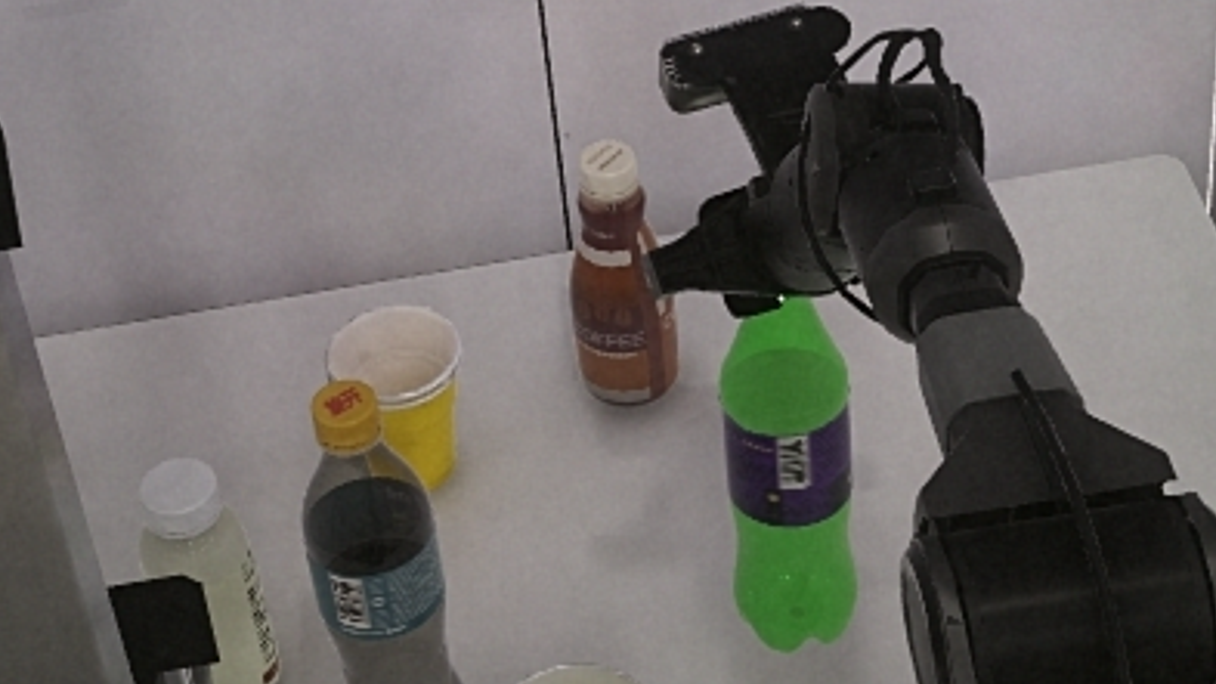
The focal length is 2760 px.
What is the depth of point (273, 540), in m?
1.510
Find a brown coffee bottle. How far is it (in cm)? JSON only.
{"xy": [626, 335], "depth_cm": 152.6}
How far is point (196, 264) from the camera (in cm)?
164.1
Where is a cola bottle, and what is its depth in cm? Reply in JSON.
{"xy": [385, 546], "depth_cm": 126.3}
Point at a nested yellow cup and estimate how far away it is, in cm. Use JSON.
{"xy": [403, 357], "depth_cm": 153.3}
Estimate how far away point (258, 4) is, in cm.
153.8
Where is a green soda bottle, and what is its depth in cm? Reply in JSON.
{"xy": [784, 555], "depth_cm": 133.7}
